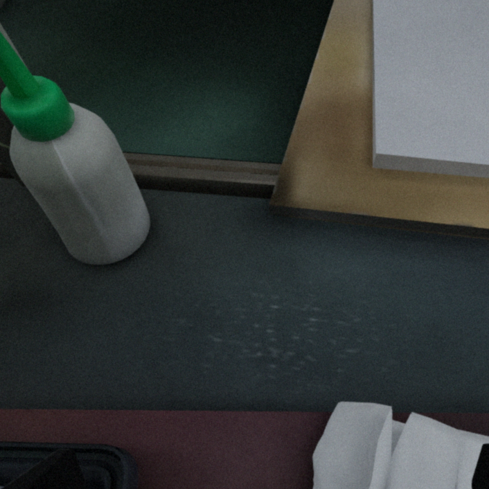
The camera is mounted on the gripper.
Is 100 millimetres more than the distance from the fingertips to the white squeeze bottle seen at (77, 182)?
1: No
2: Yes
1
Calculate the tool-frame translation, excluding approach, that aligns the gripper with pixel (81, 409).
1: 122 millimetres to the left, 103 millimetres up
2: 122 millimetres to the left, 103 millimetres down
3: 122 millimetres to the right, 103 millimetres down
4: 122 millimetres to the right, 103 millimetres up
2
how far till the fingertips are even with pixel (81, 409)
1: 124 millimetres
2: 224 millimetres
1
